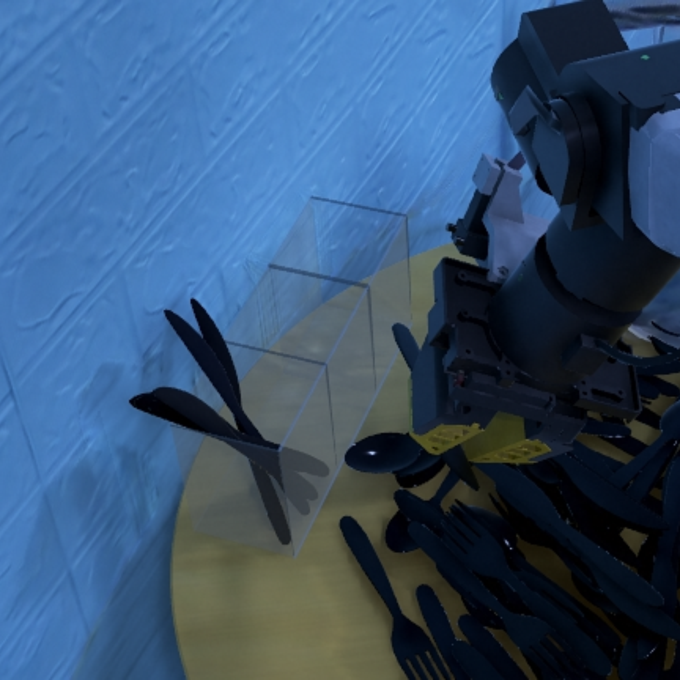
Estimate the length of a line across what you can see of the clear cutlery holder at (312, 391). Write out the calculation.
Physical span: about 24.9 cm
Edge pixels: (210, 536), (374, 208)
Span in the image = sqrt((374 - 210)^2 + (536 - 208)^2) = 367 px
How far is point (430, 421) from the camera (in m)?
0.720
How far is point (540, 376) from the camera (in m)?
0.694
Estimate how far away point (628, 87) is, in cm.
55.4
